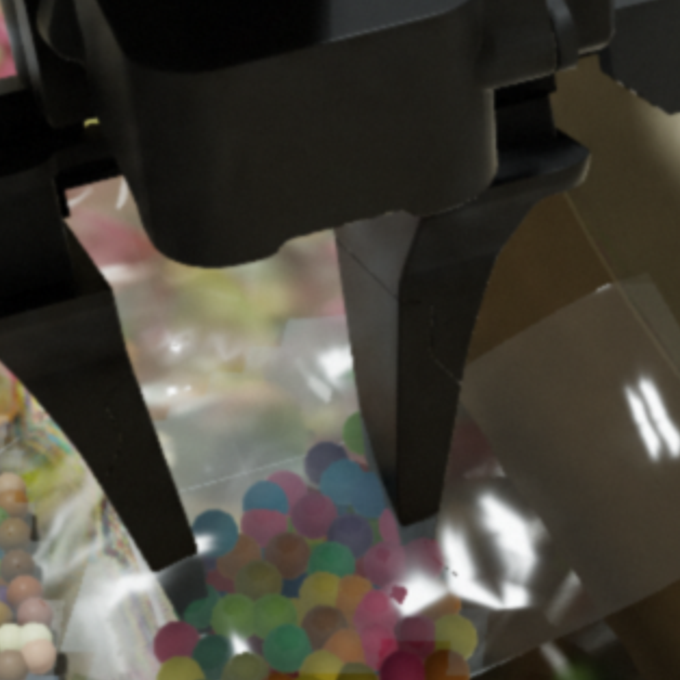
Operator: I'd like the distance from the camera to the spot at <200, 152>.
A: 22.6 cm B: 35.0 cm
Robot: B: 35.0 cm
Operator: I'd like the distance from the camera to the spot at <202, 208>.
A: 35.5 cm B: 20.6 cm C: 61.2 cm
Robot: A: 35.5 cm
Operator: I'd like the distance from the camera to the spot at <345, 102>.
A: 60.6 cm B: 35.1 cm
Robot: B: 35.1 cm
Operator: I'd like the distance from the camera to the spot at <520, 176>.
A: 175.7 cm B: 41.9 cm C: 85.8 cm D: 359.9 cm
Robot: B: 41.9 cm
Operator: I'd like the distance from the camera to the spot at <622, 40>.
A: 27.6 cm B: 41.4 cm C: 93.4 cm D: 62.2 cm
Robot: B: 41.4 cm
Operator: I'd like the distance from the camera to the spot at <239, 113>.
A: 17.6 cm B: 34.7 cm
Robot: B: 34.7 cm
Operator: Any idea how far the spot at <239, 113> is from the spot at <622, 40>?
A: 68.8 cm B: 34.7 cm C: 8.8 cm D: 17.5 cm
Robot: C: 8.8 cm
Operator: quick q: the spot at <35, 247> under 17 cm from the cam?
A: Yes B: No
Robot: B: No
